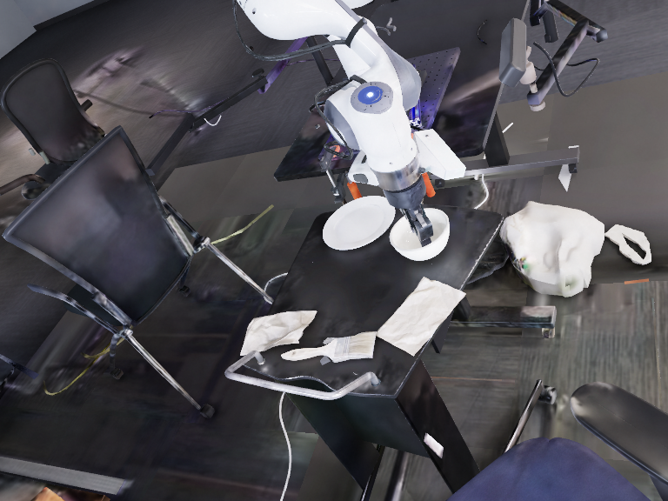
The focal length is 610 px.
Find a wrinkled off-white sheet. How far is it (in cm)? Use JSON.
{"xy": [418, 321], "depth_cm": 117.6}
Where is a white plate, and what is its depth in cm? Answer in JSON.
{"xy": [368, 220], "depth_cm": 148.6}
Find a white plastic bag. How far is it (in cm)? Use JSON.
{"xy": [537, 237], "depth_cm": 206.8}
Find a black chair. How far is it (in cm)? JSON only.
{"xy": [83, 237], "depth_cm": 196.8}
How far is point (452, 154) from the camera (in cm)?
107.5
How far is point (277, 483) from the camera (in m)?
1.92
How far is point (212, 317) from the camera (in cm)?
269.2
